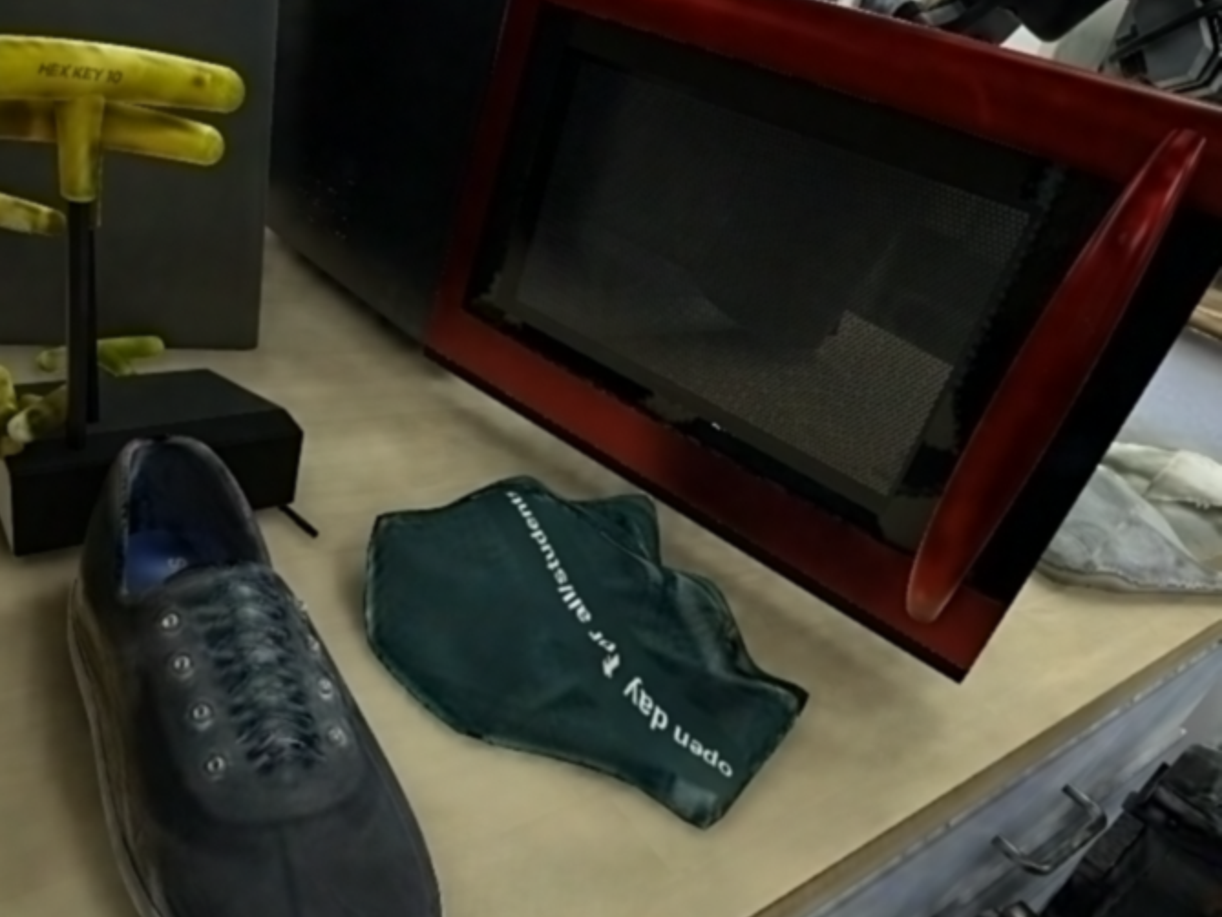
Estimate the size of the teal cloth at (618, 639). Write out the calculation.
Physical size ≈ 20.8 cm
Opposite edges: (369, 541), (801, 712)
Size in pixels = sqrt((801 - 369)^2 + (712 - 541)^2) = 465 px
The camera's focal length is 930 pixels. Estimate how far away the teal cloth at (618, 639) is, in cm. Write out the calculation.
Distance = focal length * physical size / size in pixels = 930 * 20.8 / 465 = 41.6 cm
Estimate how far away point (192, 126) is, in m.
0.374
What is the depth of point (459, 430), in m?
0.602
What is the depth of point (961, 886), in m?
0.603
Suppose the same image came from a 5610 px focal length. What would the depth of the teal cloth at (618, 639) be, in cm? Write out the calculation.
Distance = focal length * physical size / size in pixels = 5610 * 20.8 / 465 = 250.9 cm
